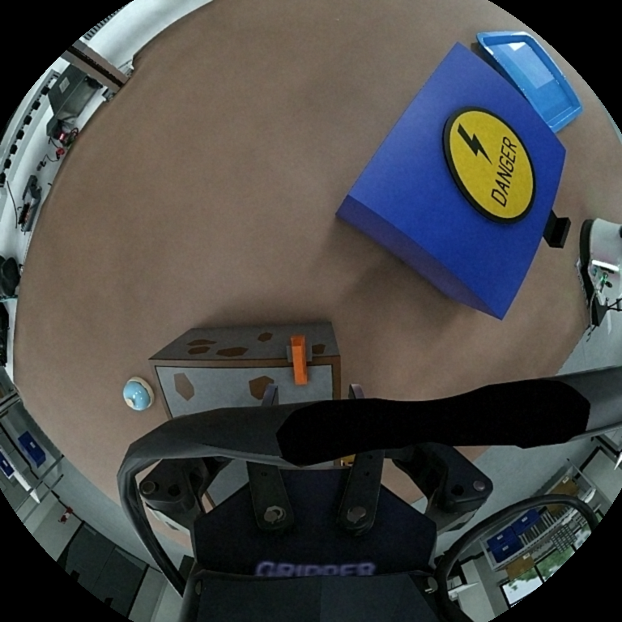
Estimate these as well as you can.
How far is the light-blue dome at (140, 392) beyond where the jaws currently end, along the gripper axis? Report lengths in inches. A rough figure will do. 7 in
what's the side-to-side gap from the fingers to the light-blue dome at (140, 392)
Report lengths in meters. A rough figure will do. Left by 0.32 m
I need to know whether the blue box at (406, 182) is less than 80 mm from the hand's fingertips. No
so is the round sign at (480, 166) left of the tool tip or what No
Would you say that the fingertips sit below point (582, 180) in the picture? Yes
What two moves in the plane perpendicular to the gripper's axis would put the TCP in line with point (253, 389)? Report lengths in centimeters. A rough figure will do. Left by 6 cm; down by 5 cm
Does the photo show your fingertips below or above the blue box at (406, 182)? Below
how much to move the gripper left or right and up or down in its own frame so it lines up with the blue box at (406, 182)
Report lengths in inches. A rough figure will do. Right by 3 in; up by 6 in
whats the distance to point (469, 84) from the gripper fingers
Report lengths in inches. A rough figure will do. 14 in
